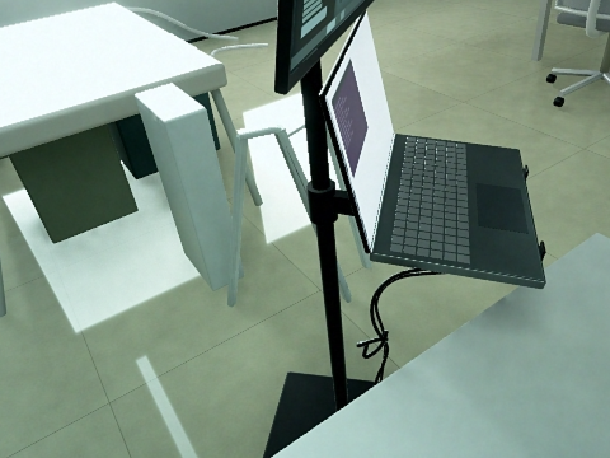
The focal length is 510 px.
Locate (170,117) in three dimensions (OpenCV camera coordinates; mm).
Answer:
(-407, -338, 1561)

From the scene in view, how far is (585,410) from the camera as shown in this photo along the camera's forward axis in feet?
2.117

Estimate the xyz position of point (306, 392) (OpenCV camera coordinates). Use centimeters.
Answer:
(0.6, 49.2, 154.0)

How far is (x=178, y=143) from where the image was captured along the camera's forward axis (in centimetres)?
159.7

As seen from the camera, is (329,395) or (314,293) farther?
(314,293)

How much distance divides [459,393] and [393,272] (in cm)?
127.5

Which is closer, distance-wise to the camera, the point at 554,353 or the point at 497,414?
the point at 497,414

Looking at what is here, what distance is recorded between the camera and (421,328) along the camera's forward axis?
1.718m

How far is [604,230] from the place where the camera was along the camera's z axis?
6.627ft

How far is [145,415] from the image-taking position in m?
1.561

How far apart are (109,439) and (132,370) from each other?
0.801 ft

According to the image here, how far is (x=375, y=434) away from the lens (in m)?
0.649

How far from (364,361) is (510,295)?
89.0 cm

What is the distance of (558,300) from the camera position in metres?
0.795

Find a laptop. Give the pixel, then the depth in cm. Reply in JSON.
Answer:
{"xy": [496, 233], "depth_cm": 74.4}

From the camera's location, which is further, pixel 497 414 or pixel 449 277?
pixel 449 277

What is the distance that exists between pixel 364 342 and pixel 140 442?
3.529 feet

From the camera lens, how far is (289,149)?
141.1cm
